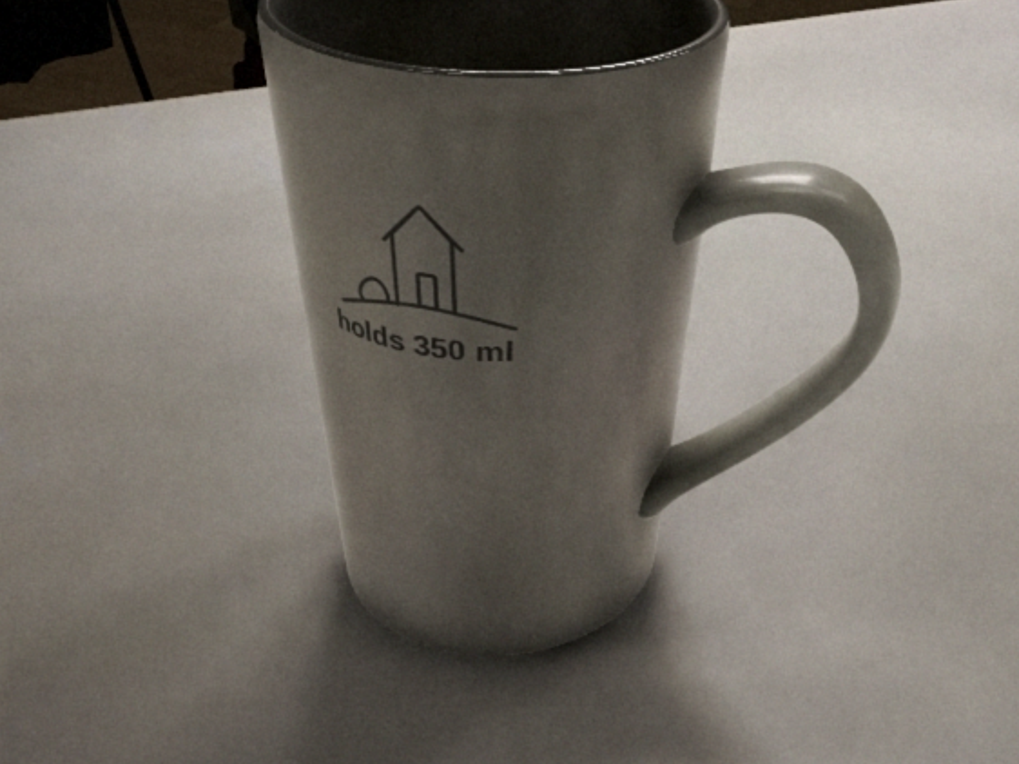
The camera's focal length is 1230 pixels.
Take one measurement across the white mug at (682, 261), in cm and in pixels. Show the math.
True size ≈ 10.7 cm
Endpoints: (306, 325), (890, 227)
Size in the image = √((890 - 306)² + (325 - 227)²) = 592 px
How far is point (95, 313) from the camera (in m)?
0.36
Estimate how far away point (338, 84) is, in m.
0.20
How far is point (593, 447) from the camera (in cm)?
23.3
